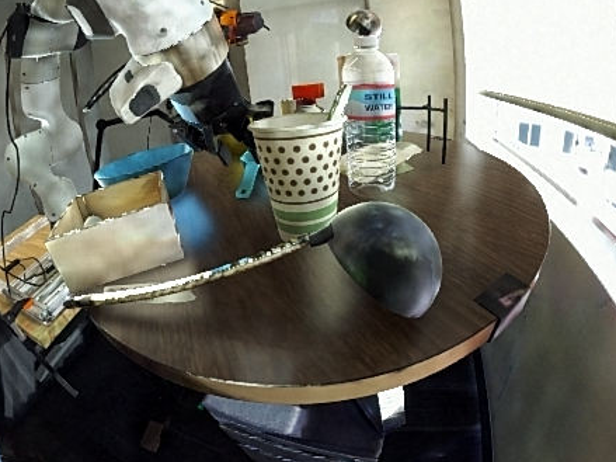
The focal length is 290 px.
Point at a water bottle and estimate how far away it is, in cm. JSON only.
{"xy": [375, 141], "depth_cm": 31.8}
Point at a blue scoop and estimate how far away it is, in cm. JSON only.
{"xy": [251, 167], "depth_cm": 43.5}
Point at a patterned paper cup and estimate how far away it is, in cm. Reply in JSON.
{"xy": [312, 142], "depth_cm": 21.9}
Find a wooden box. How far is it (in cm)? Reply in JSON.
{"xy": [132, 223], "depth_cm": 22.4}
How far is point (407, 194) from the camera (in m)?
0.35
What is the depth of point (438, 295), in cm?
18.6
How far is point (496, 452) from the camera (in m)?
0.52
